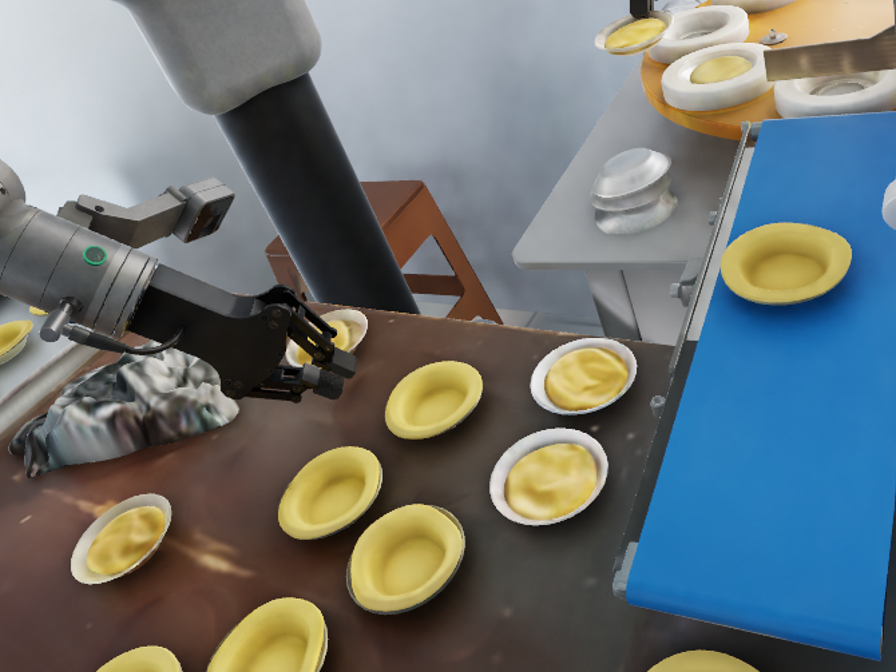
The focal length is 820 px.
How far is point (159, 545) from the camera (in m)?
0.59
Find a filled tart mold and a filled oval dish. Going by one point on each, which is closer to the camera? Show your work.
Filled tart mold: pixel (585, 373), depth ≈ 57.1 cm
Filled oval dish: pixel (617, 42), depth ≈ 76.3 cm
Compare the depths: 57.1 < 76.3
Closer: filled tart mold
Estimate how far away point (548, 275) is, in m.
1.96
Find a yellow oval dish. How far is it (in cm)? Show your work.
Pixel: (433, 398)
Edge pixels: (397, 435), (467, 364)
Apparent size = √((467 - 397)² + (435 - 364)²) = 100 px
Physical size ≈ 7.6 cm
Depth = focal length · physical size / apparent size = 820 · 7.6 / 100 = 62.3 cm
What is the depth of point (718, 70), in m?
0.76
